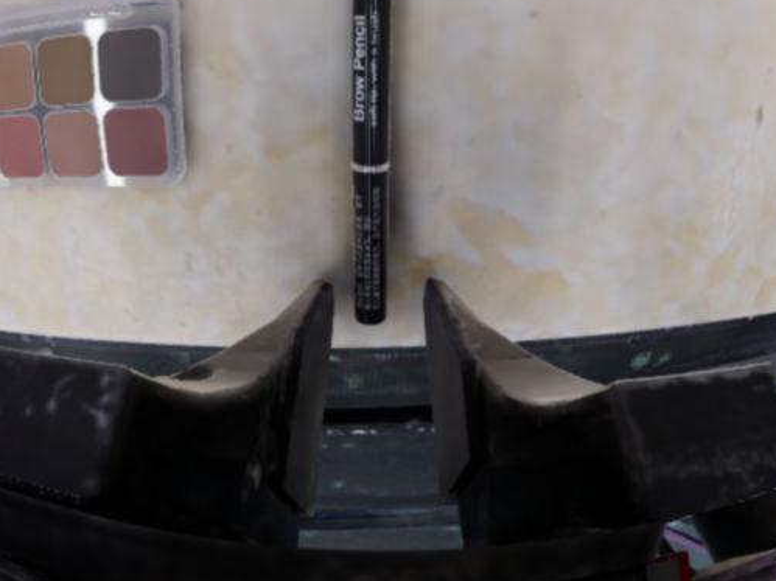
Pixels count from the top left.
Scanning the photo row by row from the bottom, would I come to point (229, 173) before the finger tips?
no
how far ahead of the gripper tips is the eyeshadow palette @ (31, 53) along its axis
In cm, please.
2.6 cm
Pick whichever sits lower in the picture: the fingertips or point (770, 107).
the fingertips
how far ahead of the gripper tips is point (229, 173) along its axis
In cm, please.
1.8 cm
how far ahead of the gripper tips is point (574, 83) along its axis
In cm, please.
3.4 cm
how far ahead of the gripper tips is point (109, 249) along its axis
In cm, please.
0.5 cm
